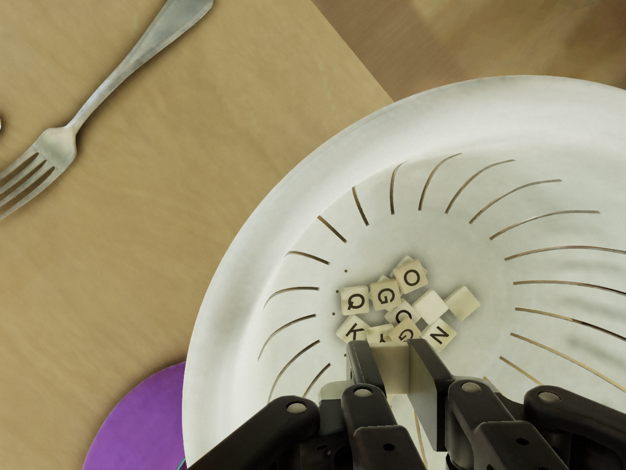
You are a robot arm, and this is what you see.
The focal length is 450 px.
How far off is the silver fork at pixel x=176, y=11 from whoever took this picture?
29 cm
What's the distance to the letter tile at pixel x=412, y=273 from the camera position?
30 cm
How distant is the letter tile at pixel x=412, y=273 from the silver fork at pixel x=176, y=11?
23 cm
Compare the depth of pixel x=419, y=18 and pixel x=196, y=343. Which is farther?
pixel x=419, y=18
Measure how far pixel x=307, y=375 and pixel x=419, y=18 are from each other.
99 cm
